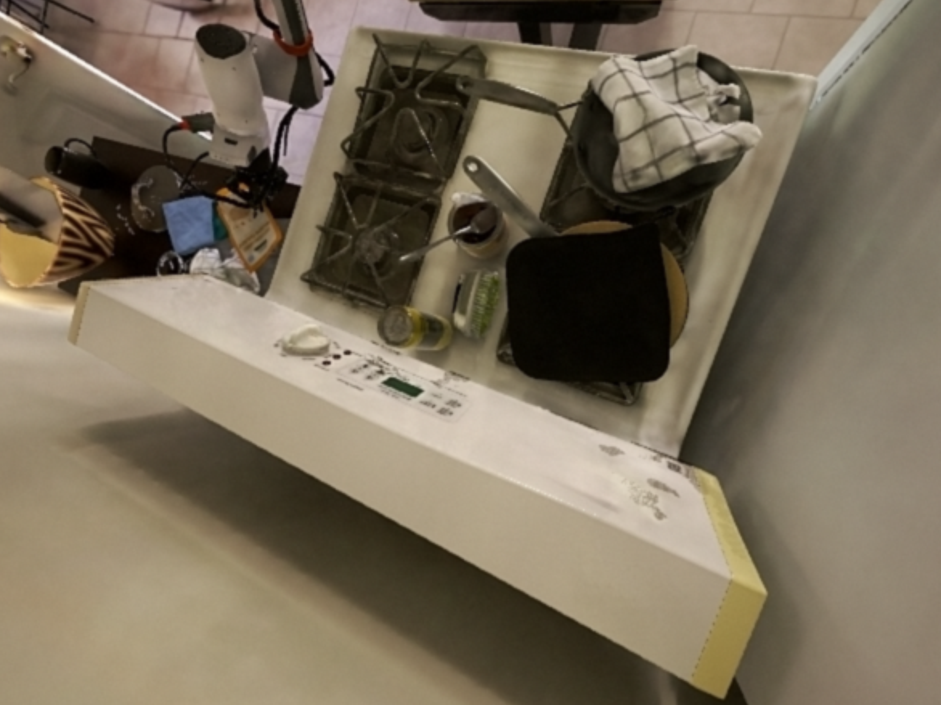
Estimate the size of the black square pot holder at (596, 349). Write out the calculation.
Actual size ≈ 17.6 cm
Edge pixels: (507, 293), (669, 293)
Size in pixels = 669 − 507 = 162 px
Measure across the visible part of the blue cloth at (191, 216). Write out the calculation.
Actual size ≈ 14.8 cm
Edge pixels: (187, 197), (200, 248)
Size in pixels = √((200 − 187)² + (248 − 197)²) = 53 px
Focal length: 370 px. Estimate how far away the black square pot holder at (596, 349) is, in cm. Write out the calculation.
Depth = focal length × actual size / size in pixels = 370 × 17.6 / 162 = 40.2 cm
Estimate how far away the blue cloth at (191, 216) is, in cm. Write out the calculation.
Depth = focal length × actual size / size in pixels = 370 × 14.8 / 53 = 103.3 cm
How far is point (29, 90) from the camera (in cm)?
109.2
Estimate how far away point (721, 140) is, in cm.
40.9
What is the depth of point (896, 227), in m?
0.291
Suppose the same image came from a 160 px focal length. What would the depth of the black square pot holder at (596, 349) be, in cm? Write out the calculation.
Depth = focal length × actual size / size in pixels = 160 × 17.6 / 162 = 17.4 cm
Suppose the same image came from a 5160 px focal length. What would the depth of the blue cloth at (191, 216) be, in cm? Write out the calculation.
Depth = focal length × actual size / size in pixels = 5160 × 14.8 / 53 = 1440.9 cm
